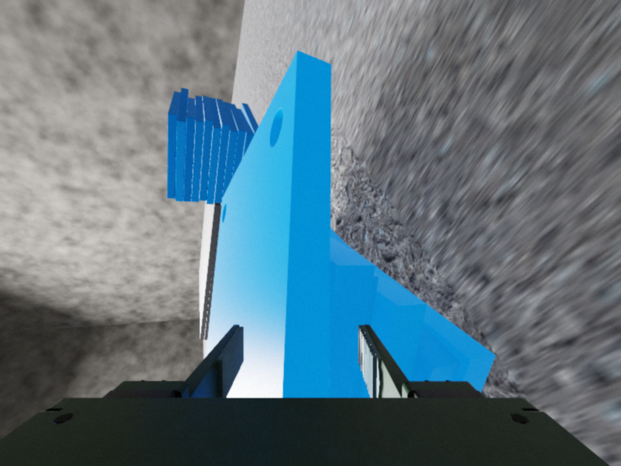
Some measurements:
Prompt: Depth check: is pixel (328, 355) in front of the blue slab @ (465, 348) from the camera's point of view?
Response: Yes.

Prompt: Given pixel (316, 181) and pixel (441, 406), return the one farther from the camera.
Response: Pixel (316, 181).

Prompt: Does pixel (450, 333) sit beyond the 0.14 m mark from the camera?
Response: Yes.

